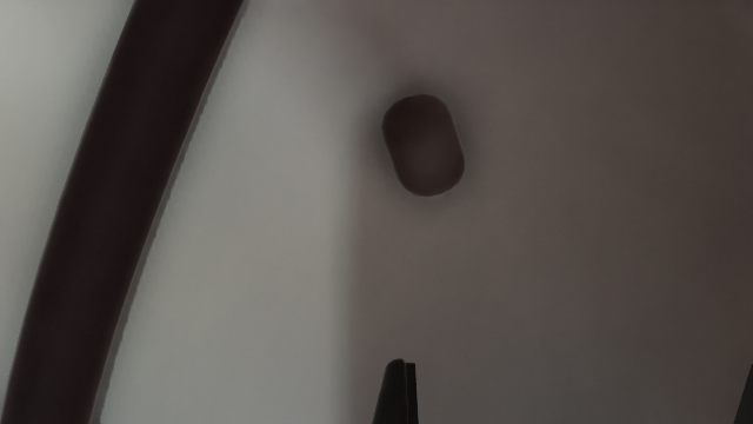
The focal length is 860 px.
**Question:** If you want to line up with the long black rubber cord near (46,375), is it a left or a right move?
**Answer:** left

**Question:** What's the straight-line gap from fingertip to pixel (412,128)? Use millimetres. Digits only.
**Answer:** 60

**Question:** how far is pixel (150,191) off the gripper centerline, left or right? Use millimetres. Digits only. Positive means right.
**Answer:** -59

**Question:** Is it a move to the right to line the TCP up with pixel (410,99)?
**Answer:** Nope.

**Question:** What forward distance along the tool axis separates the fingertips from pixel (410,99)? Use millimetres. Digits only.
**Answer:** 63

